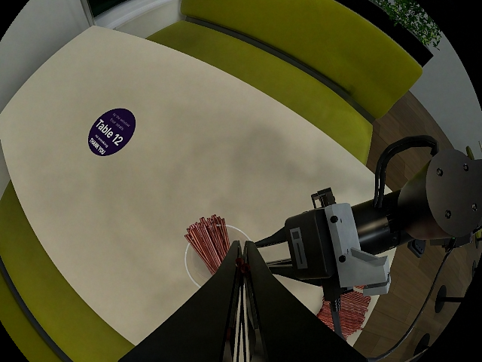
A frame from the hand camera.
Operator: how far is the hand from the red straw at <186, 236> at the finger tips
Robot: 5.2 inches in a straight line.
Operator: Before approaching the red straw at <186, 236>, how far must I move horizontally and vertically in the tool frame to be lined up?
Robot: You'd move 2.5 inches left and 2.8 inches down.
